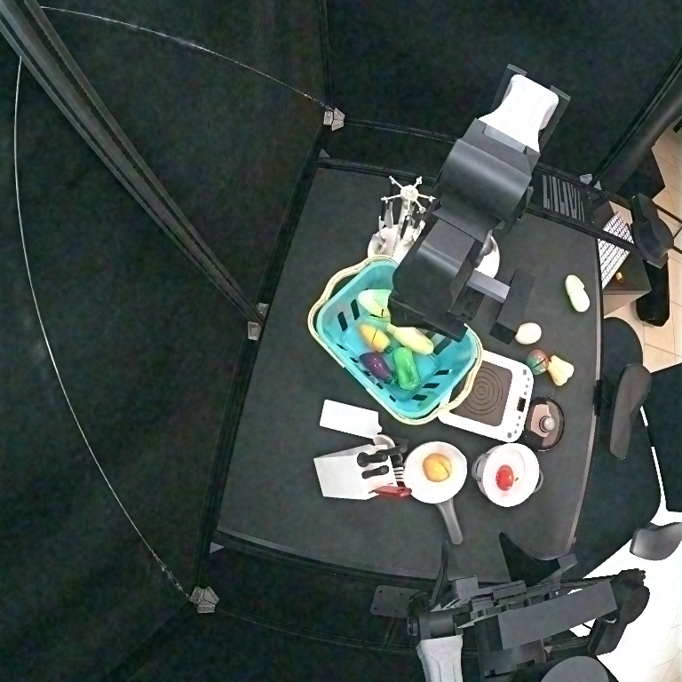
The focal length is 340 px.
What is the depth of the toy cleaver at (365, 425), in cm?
63.0
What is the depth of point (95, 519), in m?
0.260
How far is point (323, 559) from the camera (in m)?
0.555
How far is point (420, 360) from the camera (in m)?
0.637
